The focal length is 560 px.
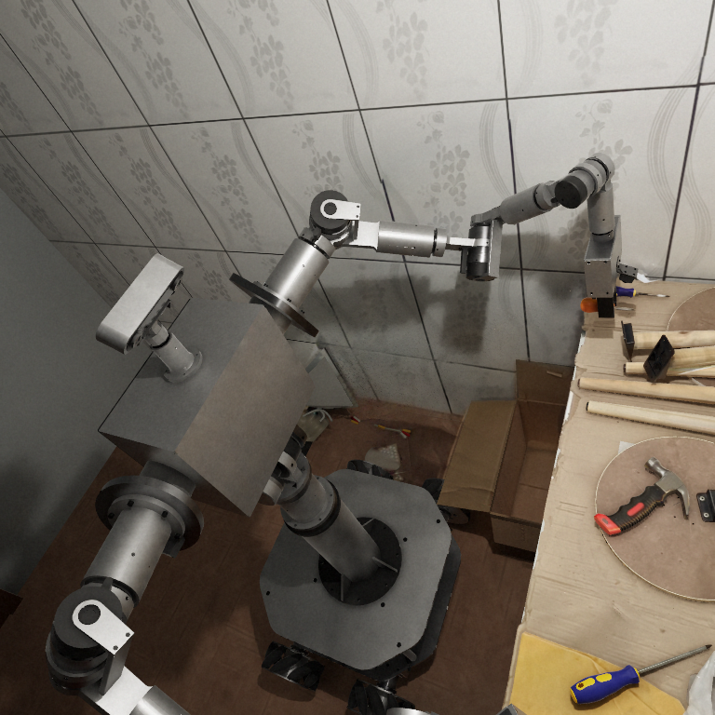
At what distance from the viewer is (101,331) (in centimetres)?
73.2

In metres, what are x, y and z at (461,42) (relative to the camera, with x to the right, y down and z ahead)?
(0.190, -0.577, 1.020)

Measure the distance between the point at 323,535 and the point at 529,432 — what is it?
920 mm

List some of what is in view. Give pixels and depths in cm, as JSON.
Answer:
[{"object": "pale wooden leg", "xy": [681, 418], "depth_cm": 102.0}]

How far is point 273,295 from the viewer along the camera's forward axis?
994mm

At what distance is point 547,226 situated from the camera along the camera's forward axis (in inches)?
50.14

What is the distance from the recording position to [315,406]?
2.292m

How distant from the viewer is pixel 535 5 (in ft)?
3.040

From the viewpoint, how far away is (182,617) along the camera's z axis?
6.609 feet

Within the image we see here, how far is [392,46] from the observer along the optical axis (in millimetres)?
1074

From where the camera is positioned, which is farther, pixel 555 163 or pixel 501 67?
pixel 555 163

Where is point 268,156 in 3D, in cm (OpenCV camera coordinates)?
(-22.8, -51.4, 142.6)

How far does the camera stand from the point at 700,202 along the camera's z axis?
109.2cm

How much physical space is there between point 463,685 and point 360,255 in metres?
1.279

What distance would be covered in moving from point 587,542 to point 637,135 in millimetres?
746

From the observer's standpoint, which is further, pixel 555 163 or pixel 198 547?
pixel 198 547

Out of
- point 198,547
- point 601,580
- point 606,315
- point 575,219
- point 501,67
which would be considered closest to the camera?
point 601,580

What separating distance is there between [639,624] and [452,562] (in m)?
0.850
